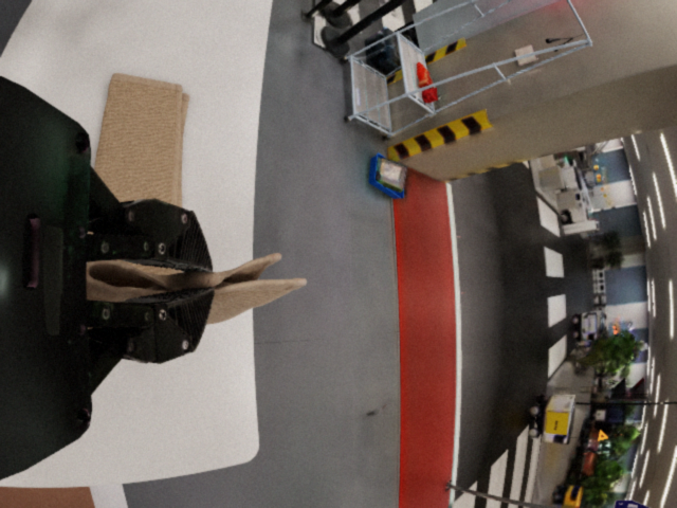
how much farther is the rack at column 408, row 84 compared to the surface at column 121, row 380
[A] 1371 mm [B] 2296 mm
A
Work out how far the surface at column 241, row 493 is from the rack at column 408, row 84.
[A] 4671 mm [B] 2393 mm
B
What is the Euclidean distance between the surface at column 121, row 380 and the surface at column 289, row 116?
[A] 2797 mm [B] 1656 mm
B
I need to know if the surface at column 358, row 219 is closer than 2900 mm to the camera.
[A] No [B] Yes
B
Roughly how far is the surface at column 193, row 458 from the surface at column 222, row 80 in the actual scene?
[A] 274 mm [B] 774 mm [C] 163 mm [D] 460 mm
B
